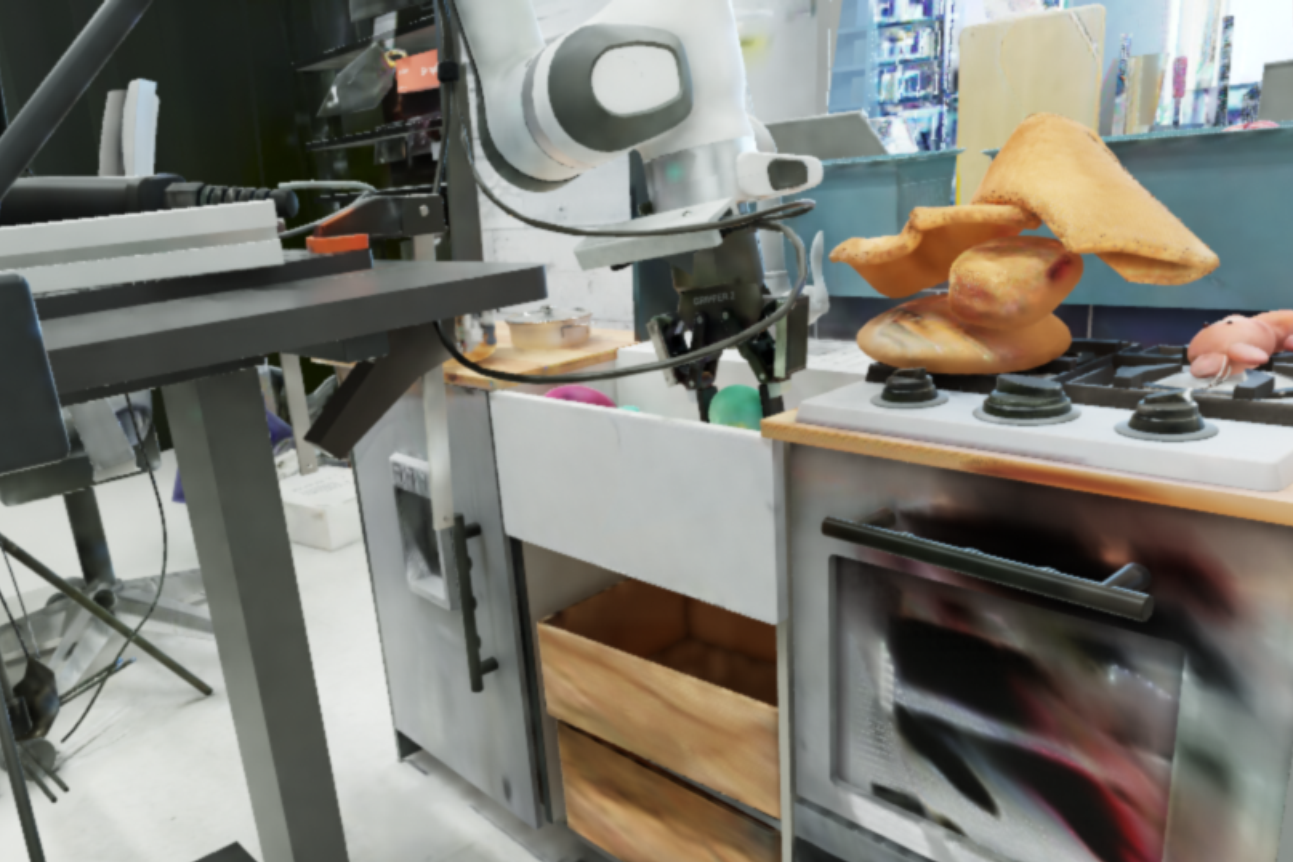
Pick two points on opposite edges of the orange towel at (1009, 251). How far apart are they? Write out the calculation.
Real size ≈ 12.1 cm
Endpoints: (976, 190), (1065, 351)
Size in the image = √((1065 - 976)² + (351 - 190)²) = 184 px
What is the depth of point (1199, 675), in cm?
58.0
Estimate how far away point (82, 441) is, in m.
1.47
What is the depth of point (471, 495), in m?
1.10
